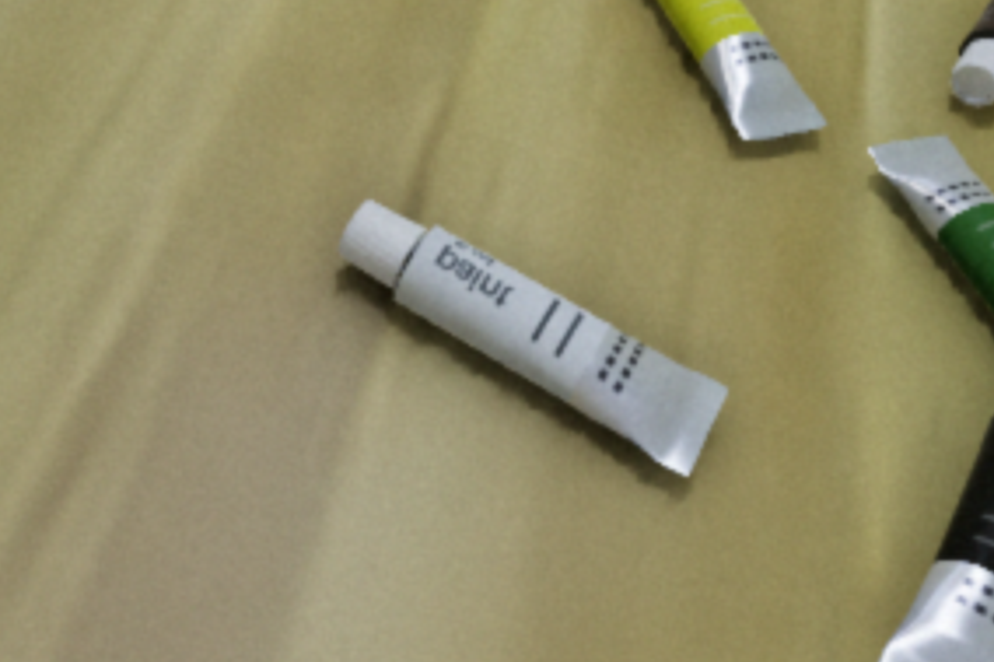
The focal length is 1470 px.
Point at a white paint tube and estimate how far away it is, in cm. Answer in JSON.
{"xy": [516, 323], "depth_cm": 22.5}
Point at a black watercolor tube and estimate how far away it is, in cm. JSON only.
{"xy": [953, 660], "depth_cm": 20.4}
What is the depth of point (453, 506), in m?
0.21
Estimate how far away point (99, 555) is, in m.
0.20
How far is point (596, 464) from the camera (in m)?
0.22
